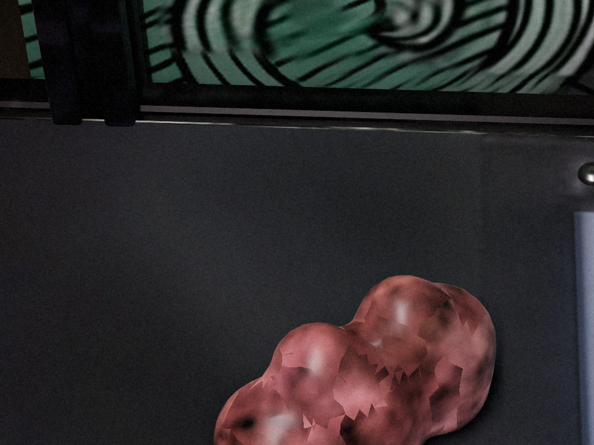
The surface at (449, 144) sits 64.4 centimeters from the camera.
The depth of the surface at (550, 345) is 58.6 centimeters.
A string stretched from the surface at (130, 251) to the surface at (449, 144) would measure 11.3 centimeters.
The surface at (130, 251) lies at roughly 61.6 centimeters from the camera.
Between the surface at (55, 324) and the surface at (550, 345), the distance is 15.2 centimeters.
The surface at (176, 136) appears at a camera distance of 65.0 centimeters.
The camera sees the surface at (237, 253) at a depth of 61.4 centimeters.
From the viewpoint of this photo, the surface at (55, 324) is 59.7 centimeters away.
